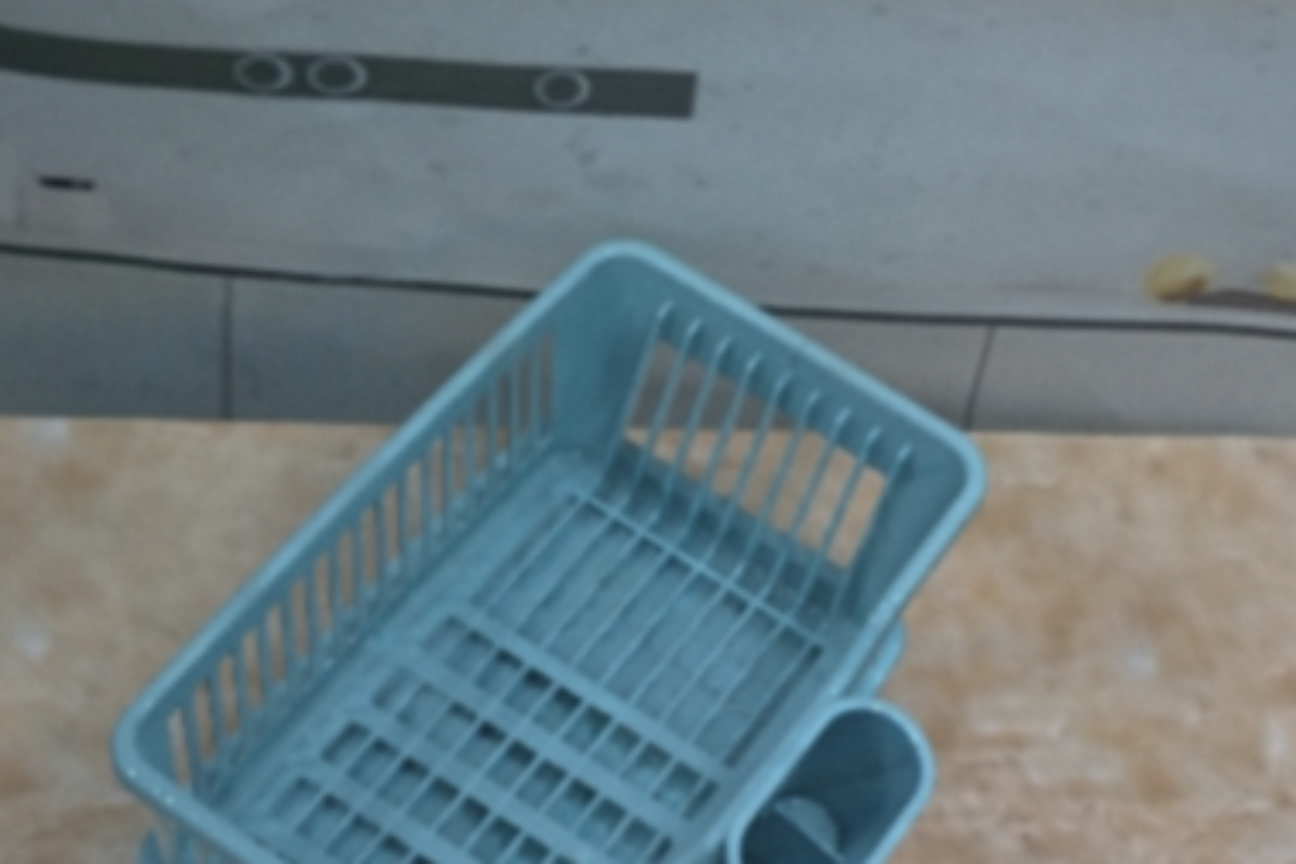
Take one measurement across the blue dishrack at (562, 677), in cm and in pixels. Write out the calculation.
Physical size ~ 29.5 cm
Edges: (312, 513), (747, 798)
Apparent size = sqrt((747 - 312)**2 + (798 - 513)**2) = 520 px
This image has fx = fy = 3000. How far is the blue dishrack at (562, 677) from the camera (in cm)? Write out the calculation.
Depth = focal length * physical size / apparent size = 3000 * 29.5 / 520 = 170.2 cm
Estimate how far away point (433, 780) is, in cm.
165.4
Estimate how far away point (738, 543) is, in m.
1.790
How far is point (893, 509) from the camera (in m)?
1.726
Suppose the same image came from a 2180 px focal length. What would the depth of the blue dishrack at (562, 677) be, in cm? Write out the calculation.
Depth = focal length * physical size / apparent size = 2180 * 29.5 / 520 = 123.7 cm
